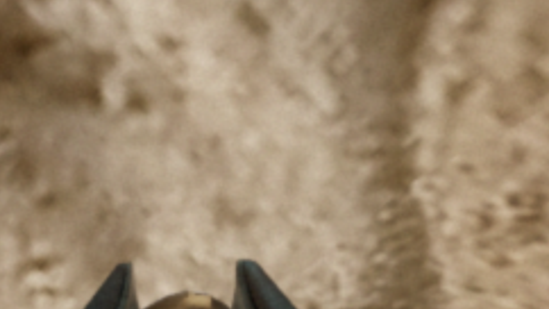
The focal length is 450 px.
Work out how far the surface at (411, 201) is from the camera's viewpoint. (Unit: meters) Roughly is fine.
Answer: 0.18 meters
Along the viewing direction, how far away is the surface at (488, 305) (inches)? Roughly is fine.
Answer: 8 inches
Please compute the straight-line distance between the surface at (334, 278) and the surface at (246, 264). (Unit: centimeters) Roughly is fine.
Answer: 10 centimeters
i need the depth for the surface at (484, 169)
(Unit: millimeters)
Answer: 172 millimeters
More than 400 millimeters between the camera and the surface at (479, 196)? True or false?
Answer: False
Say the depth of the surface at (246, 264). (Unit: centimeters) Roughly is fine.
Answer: 9 centimeters
